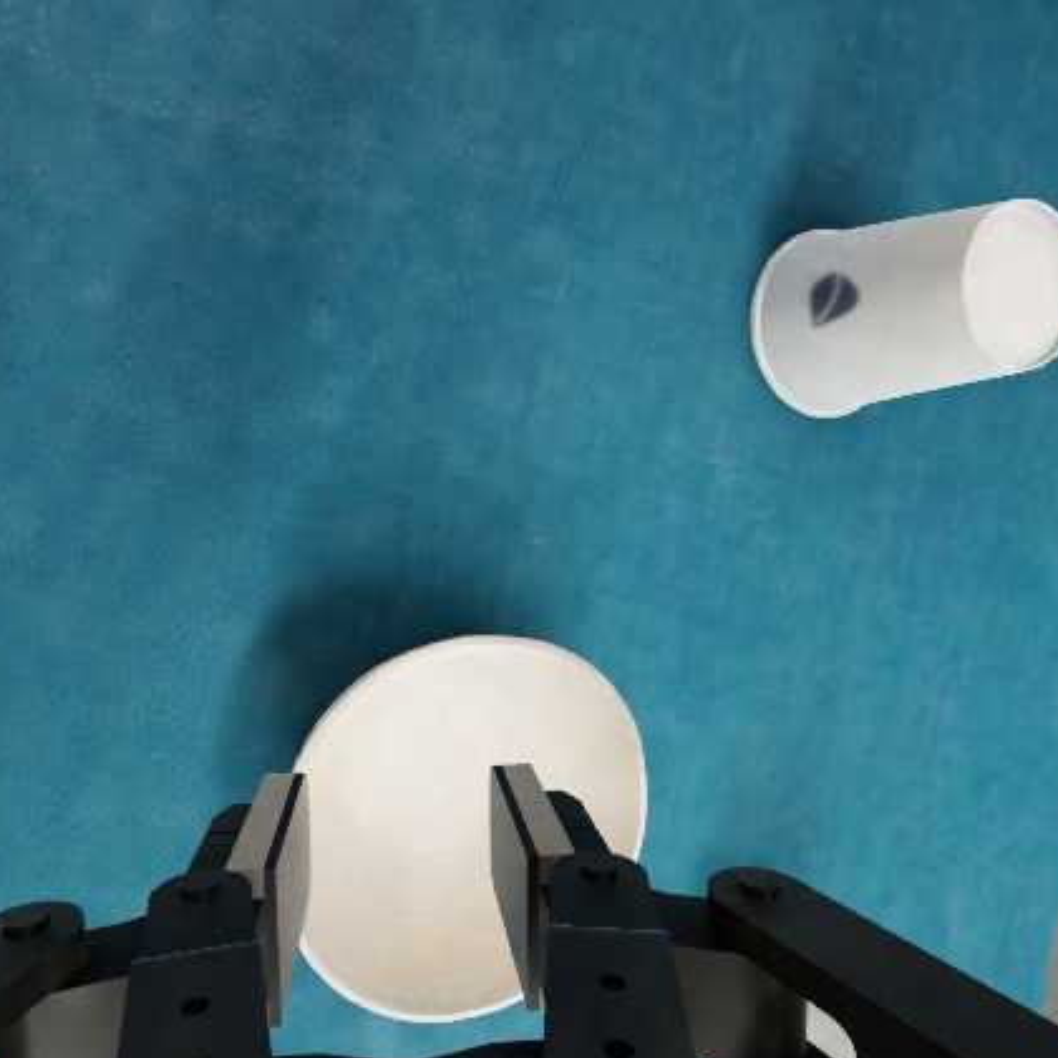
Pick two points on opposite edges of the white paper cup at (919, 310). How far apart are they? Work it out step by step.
Real size ≈ 5.9 cm
Edges: (897, 219), (938, 387)
Size in pixels = √((938 − 897)² + (387 − 219)²) = 173 px
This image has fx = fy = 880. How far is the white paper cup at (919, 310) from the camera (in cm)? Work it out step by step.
Depth = focal length × real size / size in pixels = 880 × 5.9 / 173 = 30.0 cm
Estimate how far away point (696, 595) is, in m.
0.349
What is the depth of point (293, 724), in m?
0.300
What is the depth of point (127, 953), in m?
0.103
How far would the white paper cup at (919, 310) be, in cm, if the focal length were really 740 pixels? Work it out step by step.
Depth = focal length × real size / size in pixels = 740 × 5.9 / 173 = 25.2 cm
